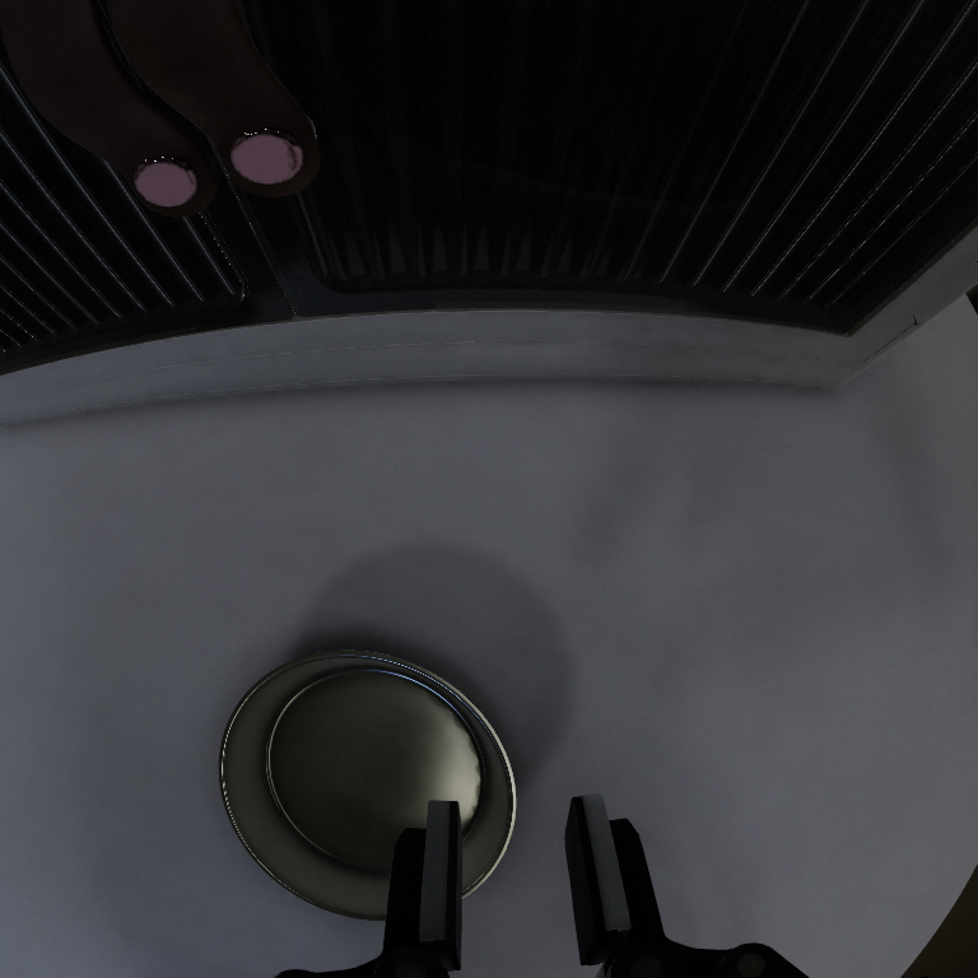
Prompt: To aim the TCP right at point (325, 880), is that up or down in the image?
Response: To point right at point (325, 880), the image-frame shift for the gripper is down.

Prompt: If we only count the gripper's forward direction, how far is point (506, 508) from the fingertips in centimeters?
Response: The along-axis distance from the fingertips to point (506, 508) works out to 9.6 cm.

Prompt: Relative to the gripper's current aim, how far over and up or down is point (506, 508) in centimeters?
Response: For the TCP to aim directly at point (506, 508), the required in-plane correction is 0.0 cm left and 4.1 cm up.

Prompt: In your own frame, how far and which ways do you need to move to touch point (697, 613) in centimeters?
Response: Using the gripper's own axes, the move from the fingertips to point (697, 613) is 7.1 cm right, 0.6 cm up and 7.7 cm forward.

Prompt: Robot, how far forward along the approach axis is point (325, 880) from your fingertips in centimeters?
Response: In the gripper's forward direction, the gap from the tips to point (325, 880) measures 1.0 cm.

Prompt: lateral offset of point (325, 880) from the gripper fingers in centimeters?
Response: The lateral shift required before the jaws line up with point (325, 880) is 6.3 cm left.

